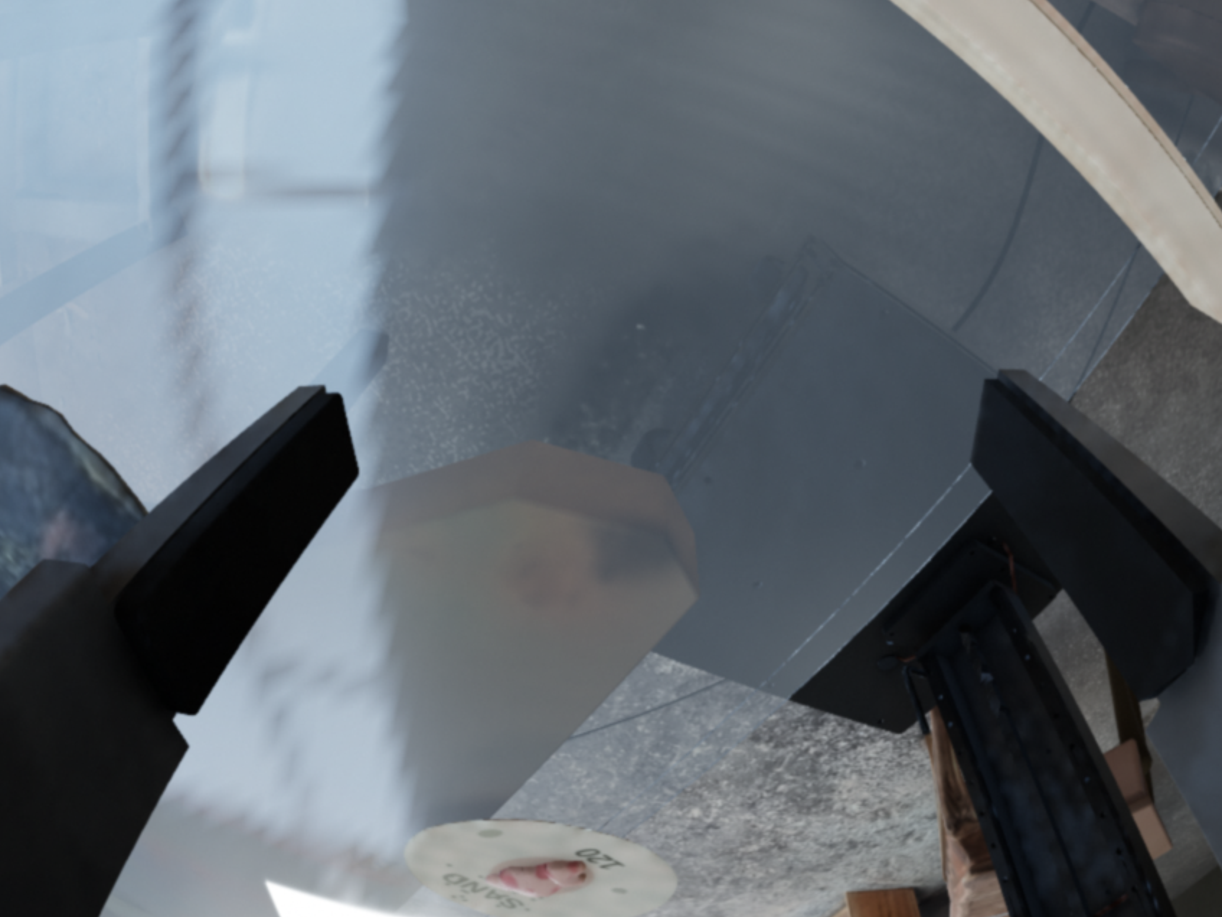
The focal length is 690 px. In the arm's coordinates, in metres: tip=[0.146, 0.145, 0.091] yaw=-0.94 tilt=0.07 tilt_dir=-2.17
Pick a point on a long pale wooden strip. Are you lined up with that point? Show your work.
Long pale wooden strip: at (1146, 169)
Spot straight below the gripper: (657, 340)
Gap right in the image ≈ 0.076 m
Gap up in the image ≈ 0.034 m
Image right, in the arm's axes = (cos(yaw), sin(yaw)) = (cos(-0.94), sin(-0.94)) = (0.590, -0.808)
Image up, in the arm's axes = (-sin(yaw), cos(yaw)) = (0.808, 0.590)
Move = gap right · image right + gap up · image up = 0.076 · (0.590, -0.808) + 0.034 · (0.808, 0.590) = (0.072, -0.041) m
Goal = tip + move = (0.146, 0.145) + (0.072, -0.041) = (0.218, 0.104) m
Distance to move = √(0.072² + (-0.041)²) = 0.083 m
Lined up (within 0.02 m)? 0.083 ≥ 0.02, so no
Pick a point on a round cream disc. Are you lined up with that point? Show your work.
Round cream disc: at (486, 851)
Spot straight below the gripper: (657, 340)
Gap right in the image ≈ -0.060 m
Gap up in the image ≈ -0.167 m
Image right, in the arm's axes = (cos(yaw), sin(yaw)) = (cos(-0.94), sin(-0.94)) = (0.590, -0.808)
Image up, in the arm's axes = (-sin(yaw), cos(yaw)) = (0.808, 0.590)
Move = gap right · image right + gap up · image up = -0.060 · (0.590, -0.808) + (-0.167) · (0.808, 0.590) = (-0.170, -0.050) m
Goal = tip + move = (0.146, 0.145) + (-0.170, -0.050) = (-0.024, 0.095) m
Distance to move = √((-0.170)² + (-0.050)²) = 0.177 m
Lined up (within 0.02 m)? 0.177 ≥ 0.02, so no
